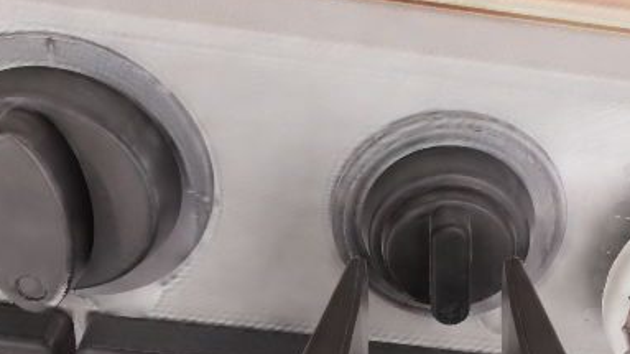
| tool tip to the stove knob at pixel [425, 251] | 1.5 centimetres |
